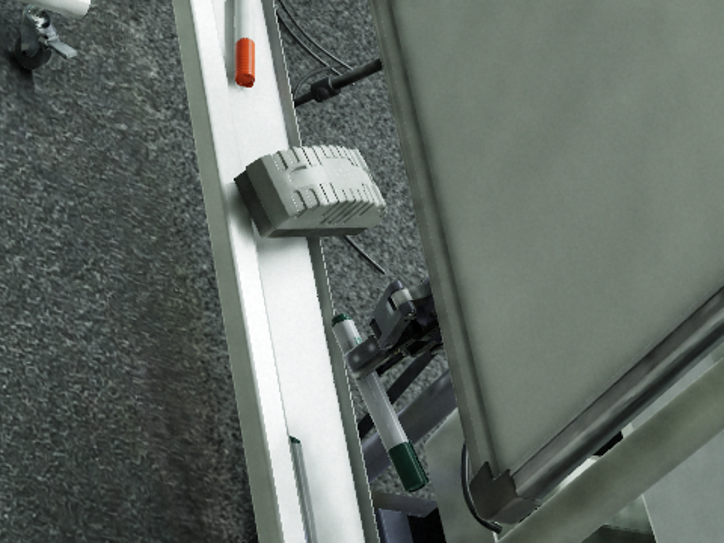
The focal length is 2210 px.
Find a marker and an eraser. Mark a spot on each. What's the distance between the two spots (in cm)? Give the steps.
Marker: at (386, 417), depth: about 161.3 cm
Eraser: at (297, 202), depth: about 169.9 cm
Difference across the image: about 17.1 cm
Depth difference = 169.9 - 161.3 = 8.6 cm
Straight-line distance = sqrt(difference across the image^2 + depth difference^2) = sqrt(17.1^2 + 8.6^2) = 19.1 cm
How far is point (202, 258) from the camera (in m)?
2.716
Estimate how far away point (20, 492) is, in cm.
234.9
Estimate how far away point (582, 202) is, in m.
1.358
